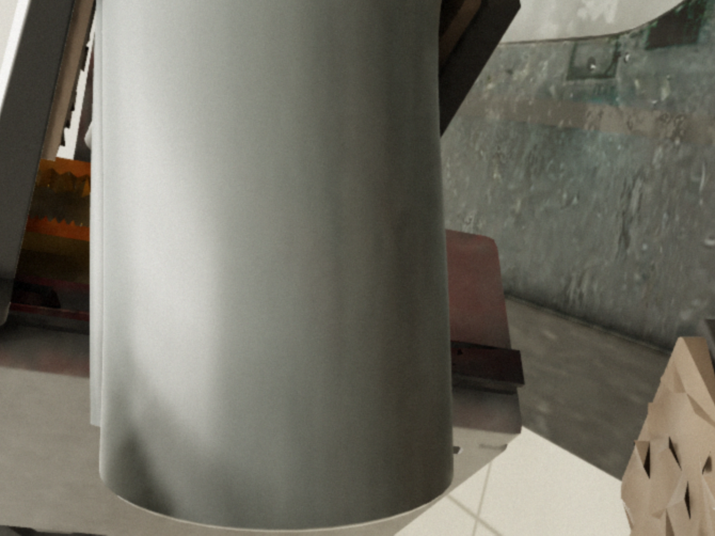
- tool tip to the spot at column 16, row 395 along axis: 2.1 inches.
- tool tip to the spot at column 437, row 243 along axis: 0.5 inches.
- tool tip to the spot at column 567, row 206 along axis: 9.6 inches.
